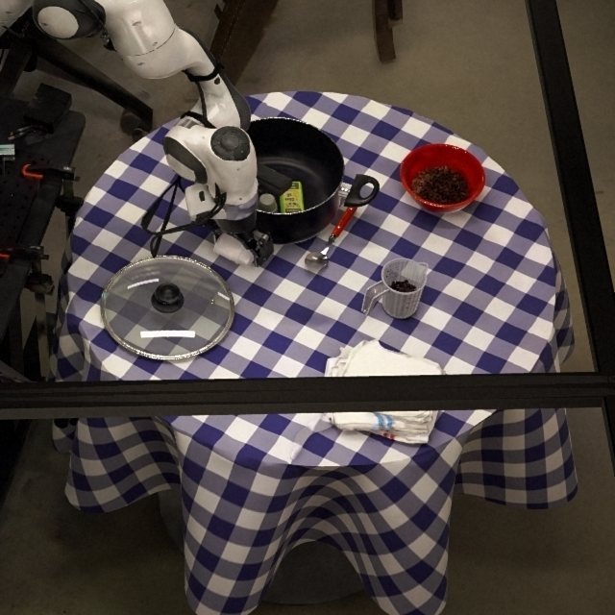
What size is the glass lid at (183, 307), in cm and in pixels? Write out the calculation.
Physical size ~ 24.4 cm
Opposite edges: (99, 307), (234, 307)
Size in pixels = 234 - 99 = 135 px
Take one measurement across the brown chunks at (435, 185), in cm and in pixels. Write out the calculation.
Physical size ~ 11.0 cm
Opposite edges: (412, 188), (467, 182)
Size in pixels = sqrt((467 - 412)**2 + (188 - 182)**2) = 55 px
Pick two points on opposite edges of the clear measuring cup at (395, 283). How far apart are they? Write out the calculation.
Physical size ~ 10.8 cm
Opposite edges: (389, 315), (401, 258)
Size in pixels = sqrt((401 - 389)**2 + (315 - 258)**2) = 58 px
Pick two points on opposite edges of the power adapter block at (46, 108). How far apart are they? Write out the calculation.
Physical size ~ 7.2 cm
Opposite edges: (30, 100), (63, 118)
Size in pixels = sqrt((63 - 30)**2 + (118 - 100)**2) = 38 px
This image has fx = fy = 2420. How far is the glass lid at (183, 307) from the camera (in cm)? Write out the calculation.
Distance from the camera = focal length * physical size / size in pixels = 2420 * 24.4 / 135 = 437.4 cm
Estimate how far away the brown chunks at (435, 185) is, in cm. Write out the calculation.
Distance from the camera = focal length * physical size / size in pixels = 2420 * 11.0 / 55 = 484.0 cm
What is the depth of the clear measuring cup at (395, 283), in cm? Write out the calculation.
Distance from the camera = focal length * physical size / size in pixels = 2420 * 10.8 / 58 = 450.6 cm
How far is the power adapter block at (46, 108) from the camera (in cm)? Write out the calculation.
Distance from the camera = focal length * physical size / size in pixels = 2420 * 7.2 / 38 = 458.5 cm
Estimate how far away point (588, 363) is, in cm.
534.5
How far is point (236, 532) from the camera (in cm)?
429.5
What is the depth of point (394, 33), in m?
5.970
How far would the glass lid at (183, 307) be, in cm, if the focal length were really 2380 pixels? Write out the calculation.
Distance from the camera = focal length * physical size / size in pixels = 2380 * 24.4 / 135 = 430.2 cm
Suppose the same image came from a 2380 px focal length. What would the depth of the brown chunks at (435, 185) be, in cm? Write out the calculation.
Distance from the camera = focal length * physical size / size in pixels = 2380 * 11.0 / 55 = 476.0 cm
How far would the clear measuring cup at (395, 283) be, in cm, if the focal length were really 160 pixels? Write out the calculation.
Distance from the camera = focal length * physical size / size in pixels = 160 * 10.8 / 58 = 29.8 cm
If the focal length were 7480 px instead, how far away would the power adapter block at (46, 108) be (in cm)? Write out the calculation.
Distance from the camera = focal length * physical size / size in pixels = 7480 * 7.2 / 38 = 1417.3 cm
